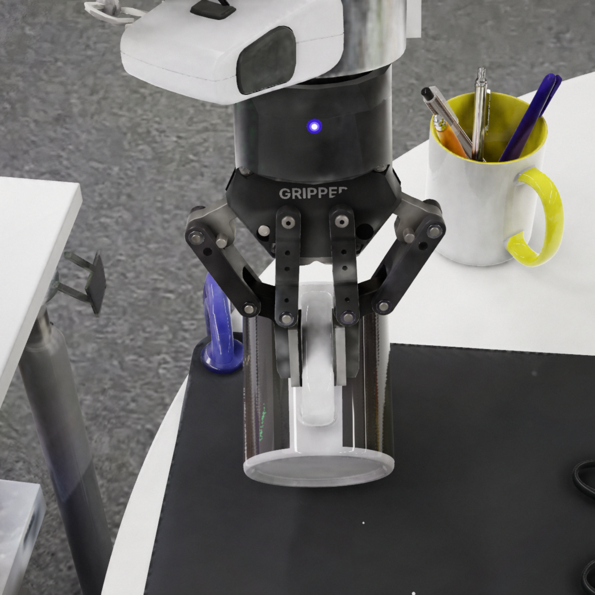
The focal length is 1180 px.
As the crow flies, the blue pen at (532, 110) to the silver pen at (479, 122) is 1.6 inches.
By my estimate, the blue pen at (532, 110) is 32.2 inches from the camera.
In this image, the depth of the silver pen at (479, 122) is roughly 33.1 inches.
